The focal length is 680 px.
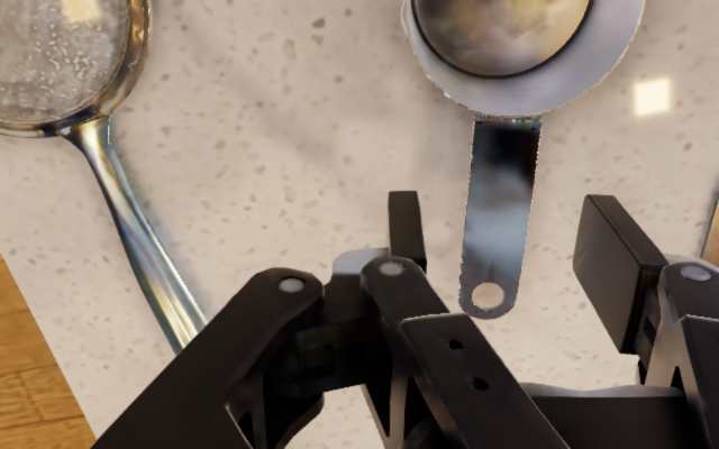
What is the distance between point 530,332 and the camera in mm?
236

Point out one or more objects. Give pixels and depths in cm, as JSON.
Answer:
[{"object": "metallic measuring cup", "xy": [578, 38], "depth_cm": 18.7}]

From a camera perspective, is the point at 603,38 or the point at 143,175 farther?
the point at 143,175

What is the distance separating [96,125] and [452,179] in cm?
10.6

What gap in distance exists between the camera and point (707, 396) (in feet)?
0.29

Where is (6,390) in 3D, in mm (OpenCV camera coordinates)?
(-733, 344, 1413)

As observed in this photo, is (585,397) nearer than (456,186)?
Yes

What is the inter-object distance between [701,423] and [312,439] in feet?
0.62

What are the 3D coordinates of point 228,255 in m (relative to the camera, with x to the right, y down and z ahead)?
(-0.042, 0.010, 0.221)

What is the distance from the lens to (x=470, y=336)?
9.9 cm

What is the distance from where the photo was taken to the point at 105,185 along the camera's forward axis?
20.5 cm

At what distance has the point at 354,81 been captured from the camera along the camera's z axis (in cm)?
19.5

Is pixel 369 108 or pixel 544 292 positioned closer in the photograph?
pixel 369 108

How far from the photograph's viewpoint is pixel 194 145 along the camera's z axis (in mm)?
204

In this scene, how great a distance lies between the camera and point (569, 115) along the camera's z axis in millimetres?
200

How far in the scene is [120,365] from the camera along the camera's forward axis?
0.24 metres

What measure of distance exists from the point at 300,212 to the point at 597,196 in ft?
0.30

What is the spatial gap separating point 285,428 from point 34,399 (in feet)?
4.93
